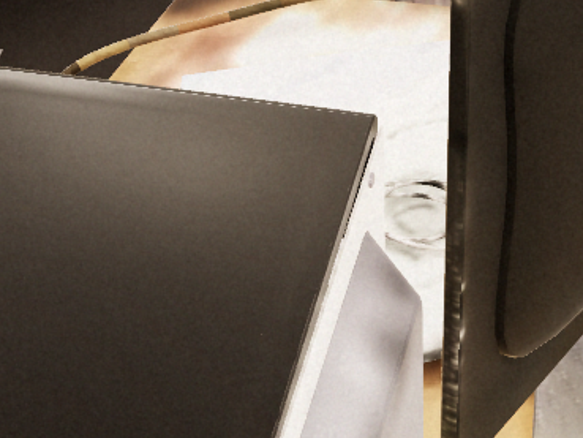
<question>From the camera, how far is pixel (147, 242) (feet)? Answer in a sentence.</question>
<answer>I'd estimate 6.5 feet.</answer>
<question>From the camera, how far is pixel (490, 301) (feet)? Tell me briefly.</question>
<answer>Maybe 8.3 feet.</answer>
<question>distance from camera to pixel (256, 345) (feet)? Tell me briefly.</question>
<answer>Maybe 6.4 feet.</answer>
